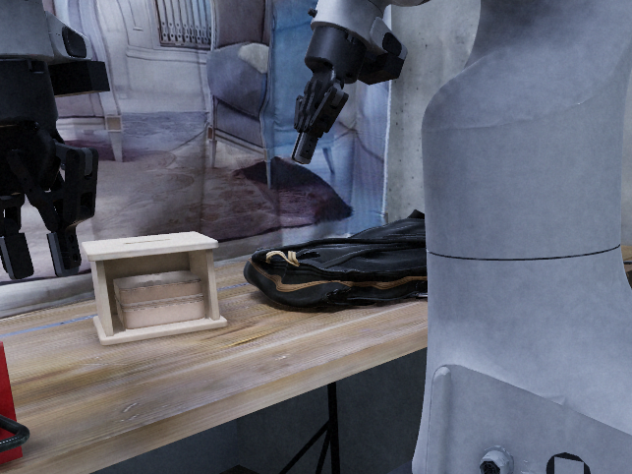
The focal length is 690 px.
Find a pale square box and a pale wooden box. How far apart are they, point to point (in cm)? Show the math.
Pale square box: at (159, 307), depth ≈ 86.4 cm
Pale wooden box: at (146, 257), depth ≈ 94.9 cm
Gap in the image plane ≈ 8.3 cm
Depth gap = 94.9 - 86.4 = 8.5 cm
Straight-line distance = sqrt(gap in the image plane^2 + depth gap^2) = sqrt(8.3^2 + 8.5^2) = 11.9 cm
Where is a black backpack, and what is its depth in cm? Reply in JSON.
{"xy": [376, 266], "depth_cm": 96.1}
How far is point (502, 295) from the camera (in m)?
0.352
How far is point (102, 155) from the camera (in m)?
1.107
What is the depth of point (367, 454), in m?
2.037
